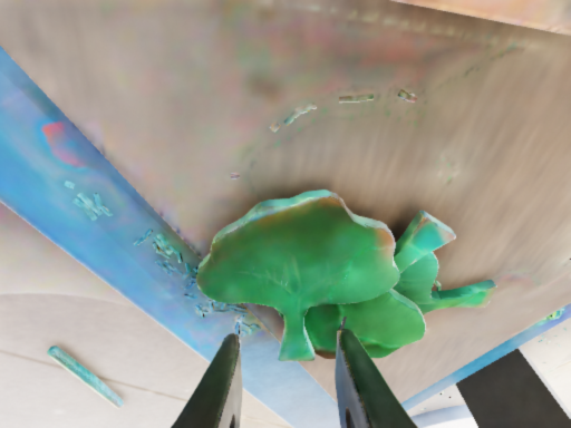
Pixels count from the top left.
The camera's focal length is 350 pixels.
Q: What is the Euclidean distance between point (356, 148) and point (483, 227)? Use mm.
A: About 54 mm.
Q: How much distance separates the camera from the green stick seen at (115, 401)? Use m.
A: It's roughly 0.220 m from the lens.
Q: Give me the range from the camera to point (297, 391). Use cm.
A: It's 17.1 cm away.
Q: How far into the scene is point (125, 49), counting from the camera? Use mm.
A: Approximately 60 mm.
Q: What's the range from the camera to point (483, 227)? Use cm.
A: Maybe 10.5 cm.
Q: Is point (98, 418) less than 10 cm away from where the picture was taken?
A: no
